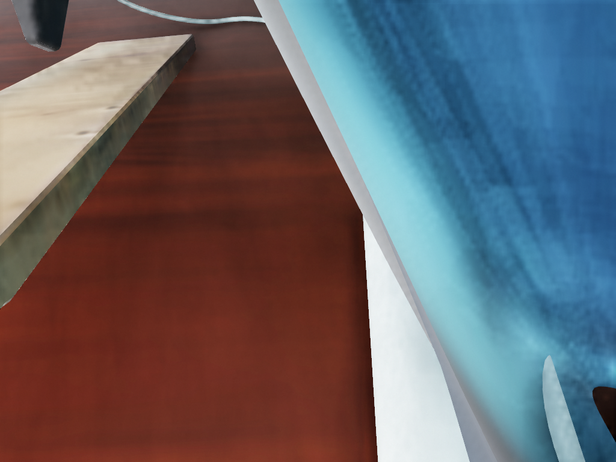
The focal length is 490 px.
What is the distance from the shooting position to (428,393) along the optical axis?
6.98 inches

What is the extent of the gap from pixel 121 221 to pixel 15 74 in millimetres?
218

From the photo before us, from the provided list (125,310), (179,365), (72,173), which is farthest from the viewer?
(125,310)

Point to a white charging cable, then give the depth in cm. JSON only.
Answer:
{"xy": [193, 20], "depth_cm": 42.7}

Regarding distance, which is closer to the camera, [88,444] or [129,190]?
[88,444]

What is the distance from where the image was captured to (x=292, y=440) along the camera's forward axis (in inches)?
7.61

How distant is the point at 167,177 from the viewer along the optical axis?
0.303m

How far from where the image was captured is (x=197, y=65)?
39.2 centimetres

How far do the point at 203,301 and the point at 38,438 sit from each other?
0.287ft

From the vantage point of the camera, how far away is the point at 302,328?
0.743 feet

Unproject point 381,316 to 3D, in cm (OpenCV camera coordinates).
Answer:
(3.0, 3.6, 20.2)

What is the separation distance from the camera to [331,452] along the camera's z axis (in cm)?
18.9

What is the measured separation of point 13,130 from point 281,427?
0.153m

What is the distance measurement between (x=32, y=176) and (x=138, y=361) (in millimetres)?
114

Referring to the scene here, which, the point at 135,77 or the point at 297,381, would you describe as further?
the point at 135,77

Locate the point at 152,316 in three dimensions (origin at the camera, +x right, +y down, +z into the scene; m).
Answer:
(-0.075, 0.041, 0.236)

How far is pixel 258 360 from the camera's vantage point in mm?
217

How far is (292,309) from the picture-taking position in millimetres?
234
